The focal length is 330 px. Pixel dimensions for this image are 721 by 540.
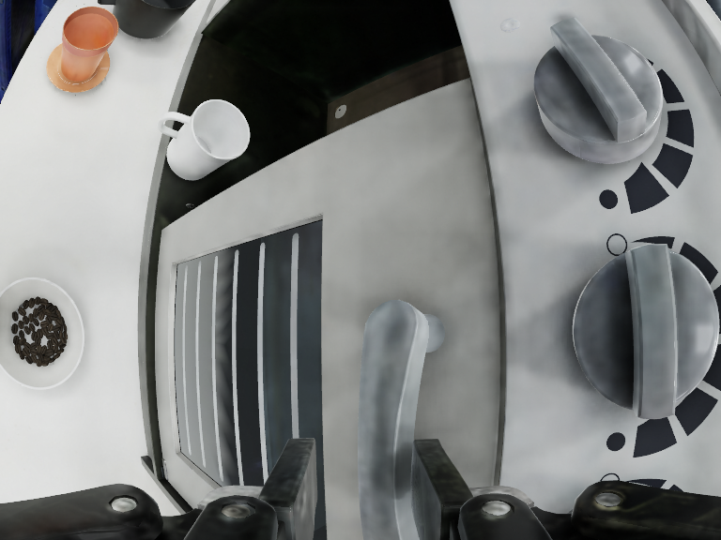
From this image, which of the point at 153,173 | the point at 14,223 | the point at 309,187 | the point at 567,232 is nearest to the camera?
the point at 567,232

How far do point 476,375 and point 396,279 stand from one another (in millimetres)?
46

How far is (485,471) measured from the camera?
9.2 centimetres

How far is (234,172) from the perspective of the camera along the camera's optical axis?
0.406 meters

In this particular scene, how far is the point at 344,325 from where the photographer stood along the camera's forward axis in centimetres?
13.8

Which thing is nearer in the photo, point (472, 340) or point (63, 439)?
point (472, 340)

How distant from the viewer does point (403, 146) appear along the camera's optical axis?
0.426 ft

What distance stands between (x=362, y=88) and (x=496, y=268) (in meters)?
0.527

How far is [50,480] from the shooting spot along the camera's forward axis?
0.211 m

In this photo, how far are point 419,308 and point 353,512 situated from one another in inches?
3.89

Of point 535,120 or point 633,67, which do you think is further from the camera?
point 535,120

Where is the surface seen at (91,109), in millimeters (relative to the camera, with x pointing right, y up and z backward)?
(-359, 215, -303)

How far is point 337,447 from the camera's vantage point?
132mm

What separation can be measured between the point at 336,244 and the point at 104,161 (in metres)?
0.390

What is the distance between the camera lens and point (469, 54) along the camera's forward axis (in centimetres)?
11.0

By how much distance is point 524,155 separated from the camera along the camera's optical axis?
0.095 m

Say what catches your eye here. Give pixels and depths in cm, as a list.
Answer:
- white bowl [40, 381]: 22.1 cm
- orange container [93, 39]: 26.6 cm
- white mug [224, 140]: 35.3 cm
- hob knob [574, 95]: 7.3 cm

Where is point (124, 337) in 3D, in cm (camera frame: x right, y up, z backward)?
(-29.5, -8.5, -33.6)
